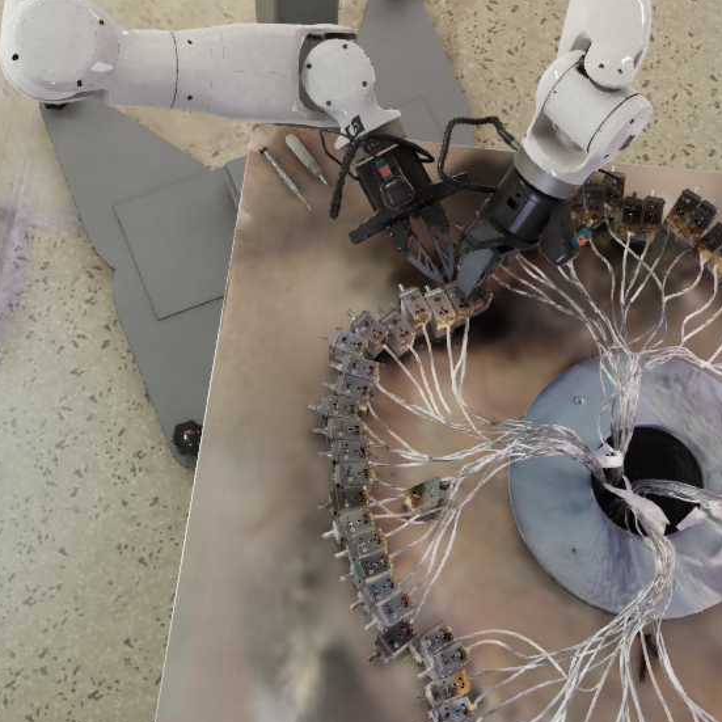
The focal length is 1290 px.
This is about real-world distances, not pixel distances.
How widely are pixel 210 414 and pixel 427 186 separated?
35.6 cm

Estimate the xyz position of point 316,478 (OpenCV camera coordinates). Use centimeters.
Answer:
(-5.0, 13.2, 144.6)

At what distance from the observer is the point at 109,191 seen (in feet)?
8.20

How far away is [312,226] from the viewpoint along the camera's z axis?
1547 mm

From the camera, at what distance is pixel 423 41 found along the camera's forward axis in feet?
8.68

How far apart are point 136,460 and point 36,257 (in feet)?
1.50

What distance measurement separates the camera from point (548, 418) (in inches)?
57.75

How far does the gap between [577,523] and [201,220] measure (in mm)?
1273

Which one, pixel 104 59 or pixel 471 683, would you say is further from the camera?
pixel 471 683

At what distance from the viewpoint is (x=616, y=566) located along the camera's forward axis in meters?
1.42

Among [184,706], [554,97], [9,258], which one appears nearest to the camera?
[554,97]

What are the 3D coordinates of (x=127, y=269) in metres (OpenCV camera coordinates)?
(-0.444, -0.175, 2.449)

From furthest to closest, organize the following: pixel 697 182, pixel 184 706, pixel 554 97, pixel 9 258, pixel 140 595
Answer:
1. pixel 9 258
2. pixel 140 595
3. pixel 697 182
4. pixel 184 706
5. pixel 554 97

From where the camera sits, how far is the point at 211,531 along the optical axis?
142.2cm

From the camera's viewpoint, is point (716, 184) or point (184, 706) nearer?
point (184, 706)

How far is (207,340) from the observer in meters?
2.41

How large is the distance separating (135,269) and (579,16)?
52.45 inches

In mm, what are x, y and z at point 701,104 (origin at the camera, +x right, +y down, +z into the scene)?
(712, -537, 2675)

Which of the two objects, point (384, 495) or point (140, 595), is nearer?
point (384, 495)

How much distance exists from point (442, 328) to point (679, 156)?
1356 millimetres

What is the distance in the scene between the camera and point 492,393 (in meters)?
1.49

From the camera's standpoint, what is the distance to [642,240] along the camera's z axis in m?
1.53

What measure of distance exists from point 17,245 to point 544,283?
4.338 ft
